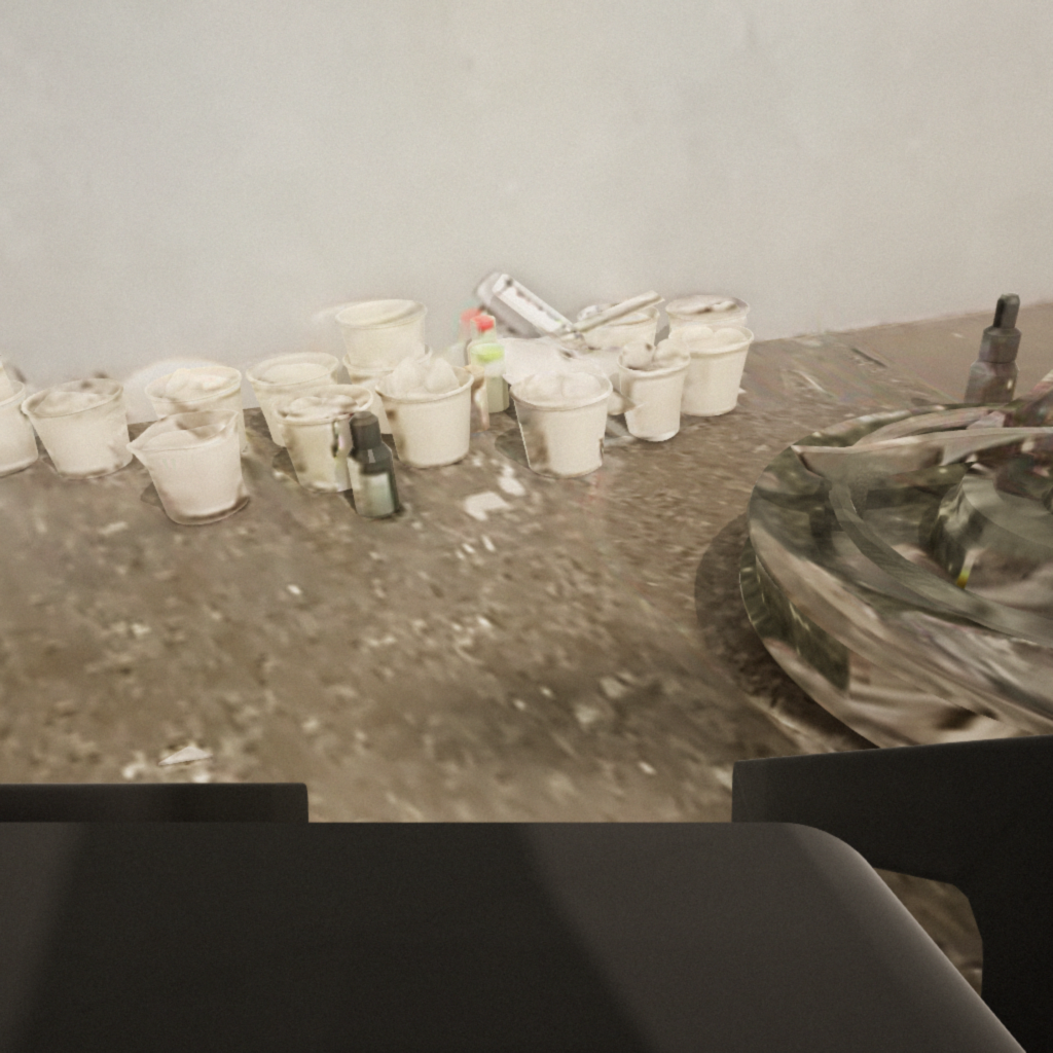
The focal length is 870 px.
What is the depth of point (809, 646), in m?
0.300
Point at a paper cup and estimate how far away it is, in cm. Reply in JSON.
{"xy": [68, 424], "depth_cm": 52.7}
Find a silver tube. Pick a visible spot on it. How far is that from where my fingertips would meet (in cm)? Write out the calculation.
Where the fingertips would meet: at (519, 820), depth ≈ 12.0 cm
Silver tube: at (535, 305), depth ≈ 61.4 cm
Ahead = object depth − fingertip depth = 61.4 − 12.0 = 49.4 cm
Right of the fingertips ≈ 0.7 cm
Down from the fingertips ≈ -19.7 cm
Total distance = √(ahead² + right² + down²) = √(49.4² + 0.7² + (-19.7)²) = 53.2 cm
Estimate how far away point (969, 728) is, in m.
0.253
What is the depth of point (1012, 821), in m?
0.055
